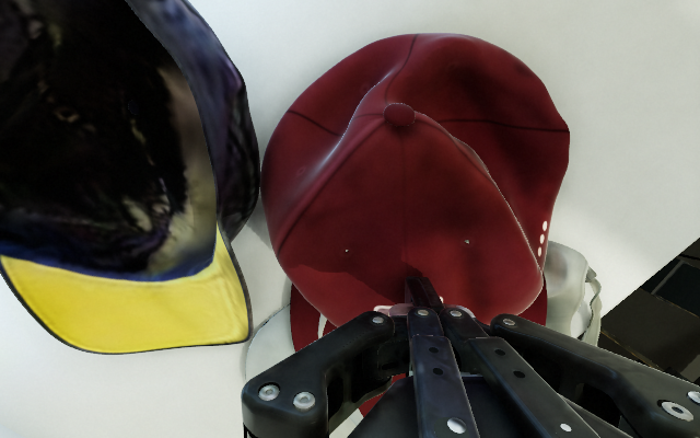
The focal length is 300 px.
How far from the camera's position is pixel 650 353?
1.154m

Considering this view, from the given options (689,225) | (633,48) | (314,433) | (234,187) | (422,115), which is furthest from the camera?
(689,225)

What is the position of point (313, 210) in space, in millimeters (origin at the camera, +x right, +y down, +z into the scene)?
(-17, -4, 141)

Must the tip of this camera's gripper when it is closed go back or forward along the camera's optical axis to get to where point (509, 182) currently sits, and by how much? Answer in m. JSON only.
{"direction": "forward", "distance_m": 0.031}

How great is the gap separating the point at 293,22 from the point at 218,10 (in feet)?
0.164

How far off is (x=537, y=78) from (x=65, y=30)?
263mm

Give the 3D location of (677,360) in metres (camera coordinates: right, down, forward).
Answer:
(1.249, 0.540, 1.161)

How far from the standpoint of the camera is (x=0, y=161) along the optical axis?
7.93 inches

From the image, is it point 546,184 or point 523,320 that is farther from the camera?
point 546,184

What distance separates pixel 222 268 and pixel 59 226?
0.138m

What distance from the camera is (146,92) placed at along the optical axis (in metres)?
0.206

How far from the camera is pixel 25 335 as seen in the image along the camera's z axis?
26.5cm

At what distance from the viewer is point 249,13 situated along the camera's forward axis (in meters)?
0.200

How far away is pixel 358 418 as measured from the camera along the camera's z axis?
242 millimetres

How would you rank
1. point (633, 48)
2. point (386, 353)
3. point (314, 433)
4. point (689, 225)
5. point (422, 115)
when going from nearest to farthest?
point (314, 433) → point (386, 353) → point (422, 115) → point (633, 48) → point (689, 225)

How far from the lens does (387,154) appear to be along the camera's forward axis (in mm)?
131

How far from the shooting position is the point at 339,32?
20.2 centimetres

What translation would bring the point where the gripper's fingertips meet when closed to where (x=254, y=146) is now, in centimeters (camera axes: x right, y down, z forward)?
(-9.3, -8.5, 1.8)

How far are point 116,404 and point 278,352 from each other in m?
0.171

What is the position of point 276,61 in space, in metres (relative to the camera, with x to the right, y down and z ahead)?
(-0.050, -0.107, 0.207)

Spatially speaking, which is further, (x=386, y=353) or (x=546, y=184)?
(x=546, y=184)

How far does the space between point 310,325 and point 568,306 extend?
19.3cm

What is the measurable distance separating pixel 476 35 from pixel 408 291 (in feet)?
0.568

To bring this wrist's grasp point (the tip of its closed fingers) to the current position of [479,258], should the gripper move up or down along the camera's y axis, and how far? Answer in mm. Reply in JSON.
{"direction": "up", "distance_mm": 20}

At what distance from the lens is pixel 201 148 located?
21.7 cm

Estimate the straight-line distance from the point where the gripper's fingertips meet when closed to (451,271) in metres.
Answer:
0.024

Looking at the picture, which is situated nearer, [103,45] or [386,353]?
[386,353]
